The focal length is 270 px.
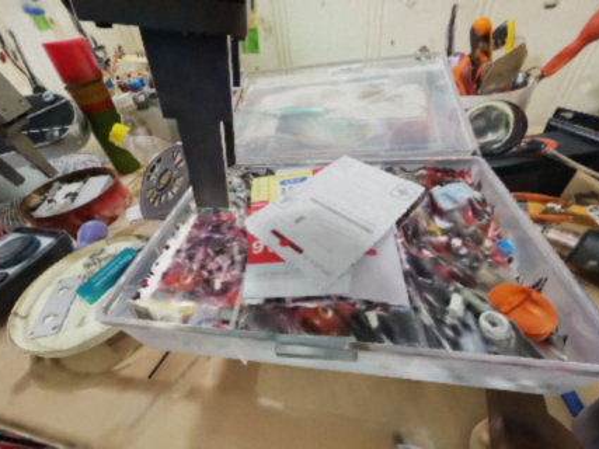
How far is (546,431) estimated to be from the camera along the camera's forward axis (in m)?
0.145

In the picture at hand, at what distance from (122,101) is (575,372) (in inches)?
23.37

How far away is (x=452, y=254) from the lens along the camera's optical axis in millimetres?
180

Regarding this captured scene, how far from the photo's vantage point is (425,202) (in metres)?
0.190

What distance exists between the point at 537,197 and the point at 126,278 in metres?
0.432

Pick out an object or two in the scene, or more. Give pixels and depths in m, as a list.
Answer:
- white card (330, 219): 0.182 m
- clear plastic box (425, 128): 0.266 m

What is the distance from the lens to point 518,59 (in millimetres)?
343

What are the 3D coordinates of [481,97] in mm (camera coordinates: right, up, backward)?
(249, 173, -372)

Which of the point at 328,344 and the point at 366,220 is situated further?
the point at 366,220

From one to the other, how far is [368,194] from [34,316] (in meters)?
0.347

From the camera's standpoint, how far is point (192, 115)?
9.3 cm

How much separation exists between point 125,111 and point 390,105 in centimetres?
43.8

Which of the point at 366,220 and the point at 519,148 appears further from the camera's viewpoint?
the point at 519,148

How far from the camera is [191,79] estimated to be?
0.085 metres

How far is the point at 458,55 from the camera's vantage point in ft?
1.188

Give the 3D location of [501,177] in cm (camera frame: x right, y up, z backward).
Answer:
(24.2, 5.6, -32.7)

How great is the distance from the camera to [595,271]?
9.87 inches
